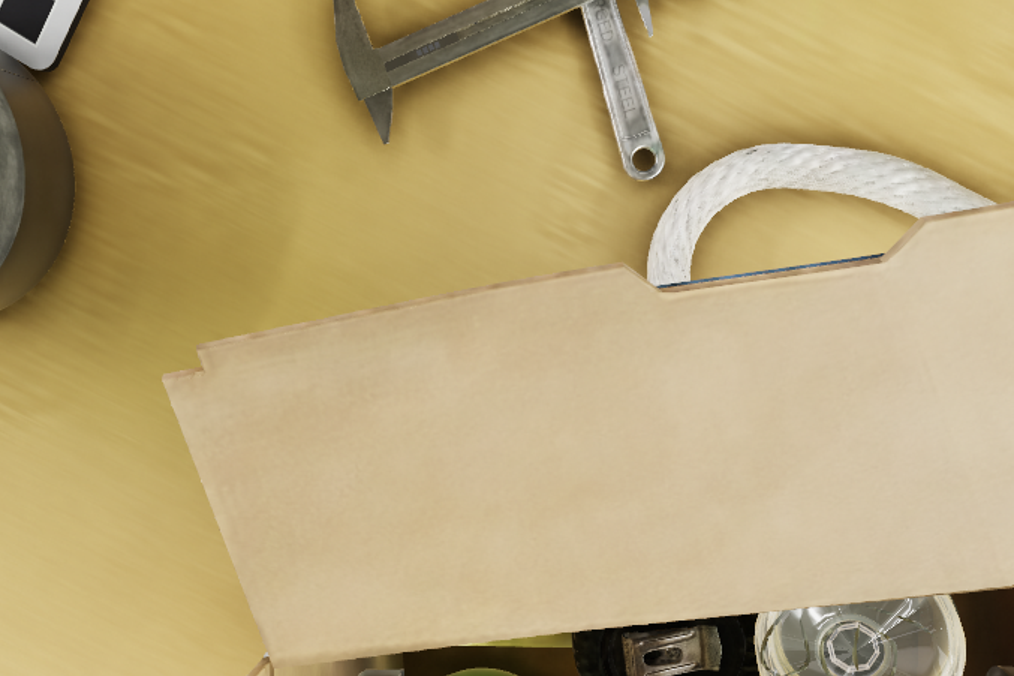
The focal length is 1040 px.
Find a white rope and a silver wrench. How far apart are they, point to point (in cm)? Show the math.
White rope: pixel (897, 192), depth: about 41.3 cm
Silver wrench: pixel (623, 81), depth: about 42.4 cm
Gap across the image: about 11.7 cm
Depth gap = 42.4 - 41.3 = 1.1 cm
Distance = sqrt(gap across the image^2 + depth gap^2) = sqrt(11.7^2 + 1.1^2) = 11.8 cm
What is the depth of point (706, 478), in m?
0.213
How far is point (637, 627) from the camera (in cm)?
36.3
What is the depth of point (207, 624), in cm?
49.3
